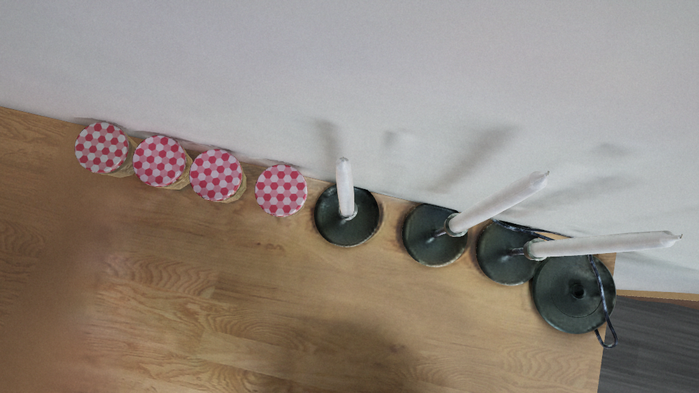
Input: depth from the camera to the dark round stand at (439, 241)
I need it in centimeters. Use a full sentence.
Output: Looking through the camera, the dark round stand at (439, 241) is about 94.4 cm away.
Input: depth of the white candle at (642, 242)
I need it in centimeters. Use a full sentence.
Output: Looking through the camera, the white candle at (642, 242) is about 51.6 cm away.
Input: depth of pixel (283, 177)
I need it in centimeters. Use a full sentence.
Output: Looking through the camera, pixel (283, 177) is about 87.4 cm away.
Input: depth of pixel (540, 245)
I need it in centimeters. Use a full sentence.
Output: Looking through the camera, pixel (540, 245) is about 76.9 cm away.
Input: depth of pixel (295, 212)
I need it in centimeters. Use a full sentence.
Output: Looking through the camera, pixel (295, 212) is about 87.4 cm away.
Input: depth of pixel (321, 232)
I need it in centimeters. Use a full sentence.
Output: Looking through the camera, pixel (321, 232) is about 94.8 cm away.
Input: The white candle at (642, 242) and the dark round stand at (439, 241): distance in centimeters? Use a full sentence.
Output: Between the white candle at (642, 242) and the dark round stand at (439, 241), the distance is 44.7 cm.
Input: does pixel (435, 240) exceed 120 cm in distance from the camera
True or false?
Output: False.
